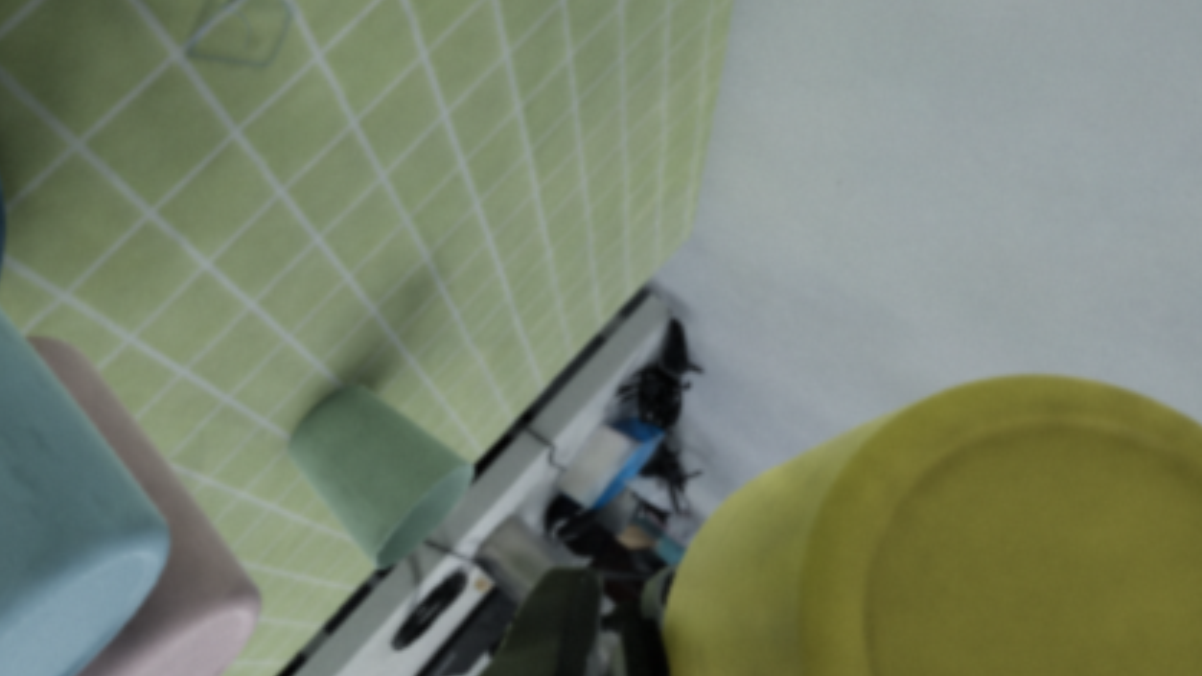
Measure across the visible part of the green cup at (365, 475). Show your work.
Physical span: about 6.4 cm
Edges: (331, 511), (416, 425)
Apparent span = sqrt((416 - 331)^2 + (511 - 425)^2) = 121 px
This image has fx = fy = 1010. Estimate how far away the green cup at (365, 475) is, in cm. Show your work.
Distance = focal length * physical span / apparent span = 1010 * 6.4 / 121 = 53.4 cm
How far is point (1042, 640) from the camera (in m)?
0.103
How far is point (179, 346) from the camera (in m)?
0.409
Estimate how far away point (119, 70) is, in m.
0.290
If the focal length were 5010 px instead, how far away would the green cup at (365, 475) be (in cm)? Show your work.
Distance = focal length * physical span / apparent span = 5010 * 6.4 / 121 = 265.0 cm
